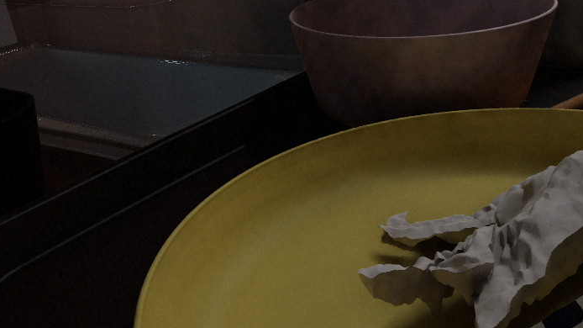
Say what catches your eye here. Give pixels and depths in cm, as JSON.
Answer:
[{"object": "white crumpled tissue", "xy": [539, 222], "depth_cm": 14.7}]

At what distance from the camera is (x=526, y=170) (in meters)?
0.22

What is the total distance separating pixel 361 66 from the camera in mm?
251

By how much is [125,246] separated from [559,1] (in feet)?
0.78

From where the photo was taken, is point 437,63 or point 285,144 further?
point 285,144

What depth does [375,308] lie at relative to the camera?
166 millimetres

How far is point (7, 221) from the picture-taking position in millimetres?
212

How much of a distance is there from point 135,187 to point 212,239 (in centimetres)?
7.0

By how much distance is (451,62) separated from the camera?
24.0 cm

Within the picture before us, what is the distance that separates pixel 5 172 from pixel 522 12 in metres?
0.24

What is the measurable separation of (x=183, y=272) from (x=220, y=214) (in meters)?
0.03

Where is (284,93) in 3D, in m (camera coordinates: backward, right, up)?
(-0.310, -0.004, 0.035)

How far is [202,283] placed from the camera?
0.18 metres

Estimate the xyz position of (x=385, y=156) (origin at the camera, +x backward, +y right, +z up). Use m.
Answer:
(-0.230, 0.034, 0.003)

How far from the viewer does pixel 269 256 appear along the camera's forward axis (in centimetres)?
19.4

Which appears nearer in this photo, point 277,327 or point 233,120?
point 277,327

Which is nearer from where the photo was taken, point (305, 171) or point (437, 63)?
point (305, 171)

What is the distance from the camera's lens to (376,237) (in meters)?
0.20
